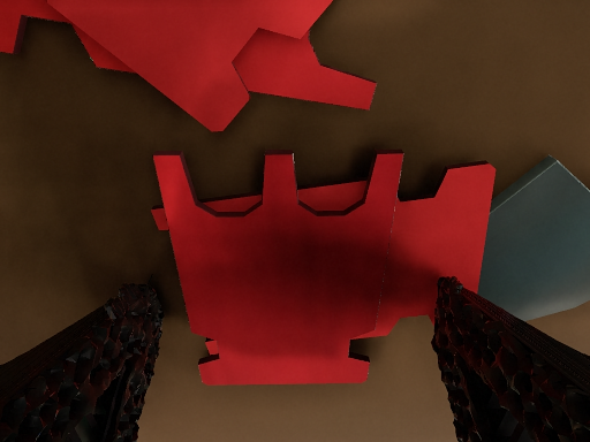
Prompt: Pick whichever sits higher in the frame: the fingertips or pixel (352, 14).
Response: pixel (352, 14)

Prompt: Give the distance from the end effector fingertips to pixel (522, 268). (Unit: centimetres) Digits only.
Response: 6.0

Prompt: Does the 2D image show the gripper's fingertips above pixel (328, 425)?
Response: yes

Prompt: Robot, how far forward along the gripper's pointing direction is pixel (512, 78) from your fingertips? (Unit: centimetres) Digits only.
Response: 0.7

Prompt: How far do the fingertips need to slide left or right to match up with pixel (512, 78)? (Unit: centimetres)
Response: 4.4 right

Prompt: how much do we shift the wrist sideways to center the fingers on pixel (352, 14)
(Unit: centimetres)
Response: 1.0 right

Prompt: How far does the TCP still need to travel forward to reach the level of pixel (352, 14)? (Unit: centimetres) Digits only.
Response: 0.5

